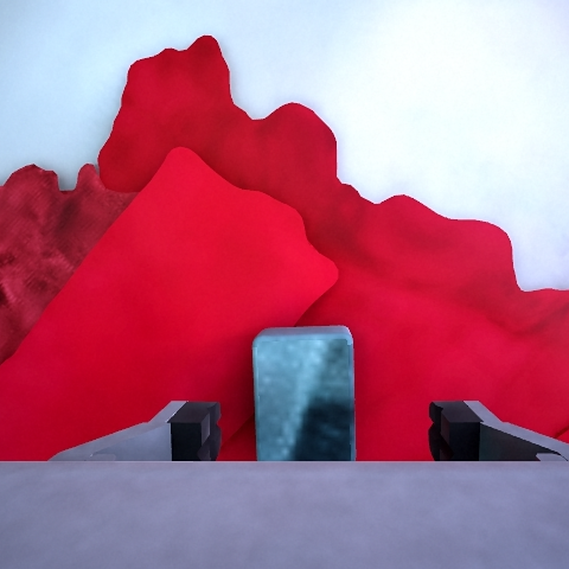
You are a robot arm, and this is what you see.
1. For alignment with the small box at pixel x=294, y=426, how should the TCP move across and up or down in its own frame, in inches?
left: 0.5, then down: 0.9
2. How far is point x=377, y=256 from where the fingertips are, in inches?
3.7
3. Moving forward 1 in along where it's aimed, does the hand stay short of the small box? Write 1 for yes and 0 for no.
1
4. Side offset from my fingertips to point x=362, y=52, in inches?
right: 0.8
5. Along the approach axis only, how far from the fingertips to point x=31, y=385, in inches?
2.5
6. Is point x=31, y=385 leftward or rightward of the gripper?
left
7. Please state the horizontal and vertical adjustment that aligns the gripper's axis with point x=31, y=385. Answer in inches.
left: 6.0, then down: 0.5
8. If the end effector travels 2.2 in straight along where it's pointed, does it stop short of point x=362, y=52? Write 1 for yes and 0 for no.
1
